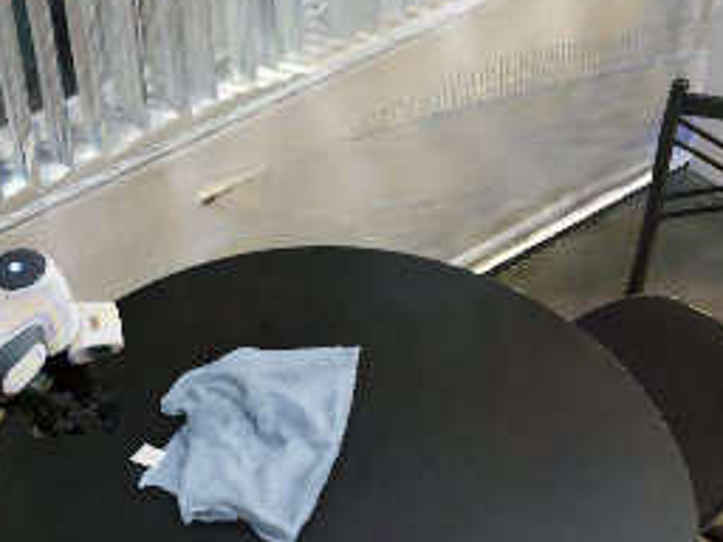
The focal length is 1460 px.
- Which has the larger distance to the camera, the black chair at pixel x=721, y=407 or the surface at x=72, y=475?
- The black chair at pixel x=721, y=407
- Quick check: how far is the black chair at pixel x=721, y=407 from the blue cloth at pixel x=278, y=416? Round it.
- Approximately 3 ft
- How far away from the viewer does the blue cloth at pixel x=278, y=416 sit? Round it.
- Approximately 8 ft
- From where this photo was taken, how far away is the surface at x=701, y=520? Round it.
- Approximately 9 ft
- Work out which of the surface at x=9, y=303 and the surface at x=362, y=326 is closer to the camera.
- The surface at x=9, y=303
